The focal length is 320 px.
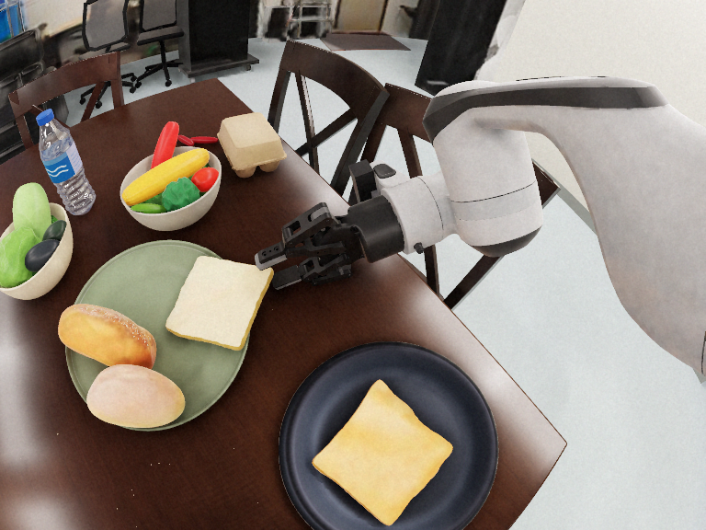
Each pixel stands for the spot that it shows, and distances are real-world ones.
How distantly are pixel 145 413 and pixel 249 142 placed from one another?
43.1 cm

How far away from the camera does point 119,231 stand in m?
0.418

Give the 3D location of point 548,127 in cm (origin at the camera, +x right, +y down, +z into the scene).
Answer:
(11.2, -7.9, 14.6)

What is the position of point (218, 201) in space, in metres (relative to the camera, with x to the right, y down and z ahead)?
(-0.225, -0.105, 0.490)

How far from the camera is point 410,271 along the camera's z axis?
47.4cm

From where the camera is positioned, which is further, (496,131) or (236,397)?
(236,397)

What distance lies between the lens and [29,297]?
28.6cm

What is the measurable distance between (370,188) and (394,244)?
3.52 inches

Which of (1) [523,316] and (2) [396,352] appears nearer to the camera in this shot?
(2) [396,352]

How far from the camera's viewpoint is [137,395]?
241 millimetres

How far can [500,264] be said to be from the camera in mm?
1601

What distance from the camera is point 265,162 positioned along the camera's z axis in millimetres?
516

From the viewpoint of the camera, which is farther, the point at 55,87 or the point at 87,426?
the point at 55,87

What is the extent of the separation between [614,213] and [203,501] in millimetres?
410

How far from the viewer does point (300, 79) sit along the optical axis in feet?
2.406

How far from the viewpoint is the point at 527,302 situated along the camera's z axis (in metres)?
1.478

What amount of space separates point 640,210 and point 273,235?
0.447 m

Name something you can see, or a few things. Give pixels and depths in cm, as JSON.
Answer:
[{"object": "toy eggplant", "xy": [38, 252], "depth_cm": 27.9}, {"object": "orange bread", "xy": [138, 347], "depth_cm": 27.8}, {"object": "pale bread", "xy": [151, 402], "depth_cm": 24.8}, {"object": "dining chair", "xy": [347, 74], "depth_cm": 64.2}, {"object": "white bread slice", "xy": [231, 296], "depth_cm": 36.2}, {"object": "clear water bottle", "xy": [63, 159], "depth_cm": 32.5}]
